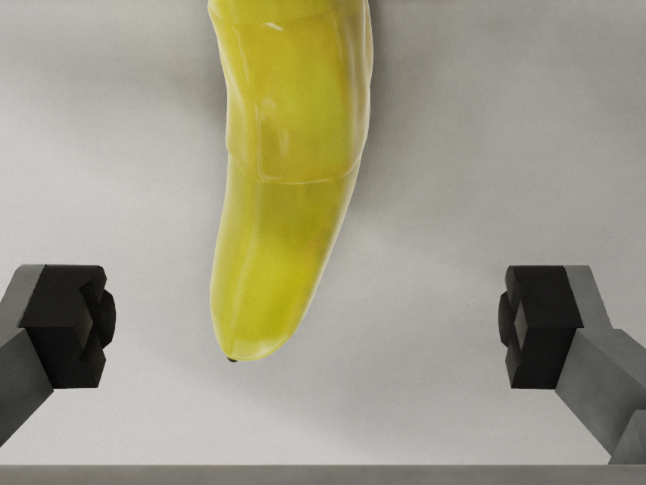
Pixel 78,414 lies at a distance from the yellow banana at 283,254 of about 0.166 meters.
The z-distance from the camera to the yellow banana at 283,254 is 0.197 meters.
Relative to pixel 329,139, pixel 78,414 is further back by 0.142 meters.
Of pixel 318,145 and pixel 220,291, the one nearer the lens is pixel 318,145.
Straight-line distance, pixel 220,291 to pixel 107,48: 0.075 meters.
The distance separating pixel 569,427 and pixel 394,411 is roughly 0.079 meters.
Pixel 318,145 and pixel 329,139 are 0.003 meters apart.
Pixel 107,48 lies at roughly 0.193 meters from the camera.
